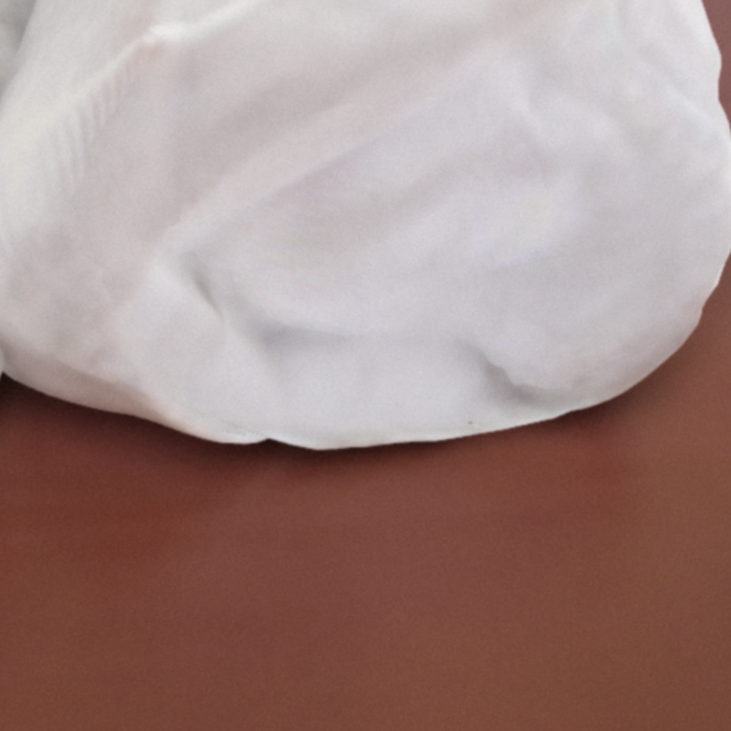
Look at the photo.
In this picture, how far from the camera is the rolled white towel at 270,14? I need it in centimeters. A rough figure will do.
~16 cm
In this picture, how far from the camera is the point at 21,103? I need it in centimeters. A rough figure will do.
~18 cm
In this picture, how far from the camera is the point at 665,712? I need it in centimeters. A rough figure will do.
~20 cm
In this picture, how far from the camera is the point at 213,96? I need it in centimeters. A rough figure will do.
~16 cm
